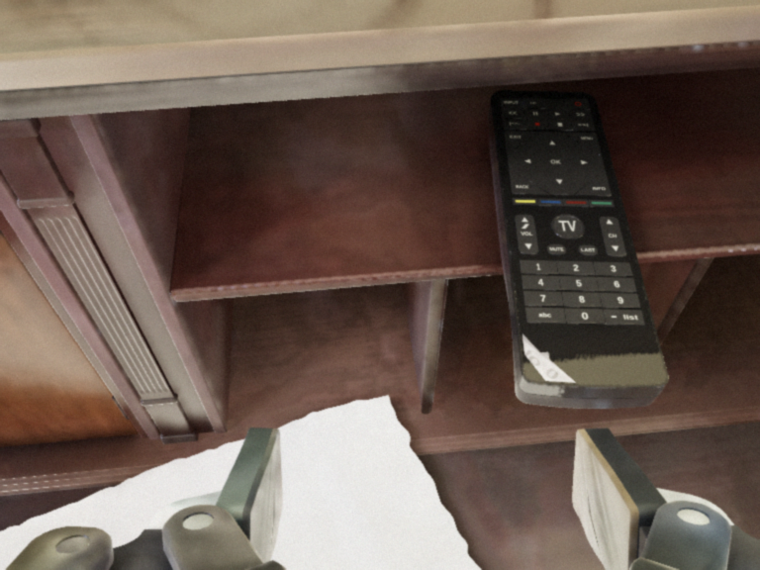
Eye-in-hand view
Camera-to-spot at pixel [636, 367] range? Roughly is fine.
about 23 cm
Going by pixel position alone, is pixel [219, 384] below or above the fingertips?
above
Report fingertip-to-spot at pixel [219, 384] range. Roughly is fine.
about 23 cm
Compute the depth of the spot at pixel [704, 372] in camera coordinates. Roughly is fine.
about 41 cm
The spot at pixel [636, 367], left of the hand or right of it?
right
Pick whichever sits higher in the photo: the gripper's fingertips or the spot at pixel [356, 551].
the gripper's fingertips
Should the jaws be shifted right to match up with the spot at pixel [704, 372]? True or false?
true
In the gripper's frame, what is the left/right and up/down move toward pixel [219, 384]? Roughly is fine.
left: 10 cm, down: 6 cm
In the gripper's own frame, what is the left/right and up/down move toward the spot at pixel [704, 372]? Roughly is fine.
right: 18 cm, down: 6 cm
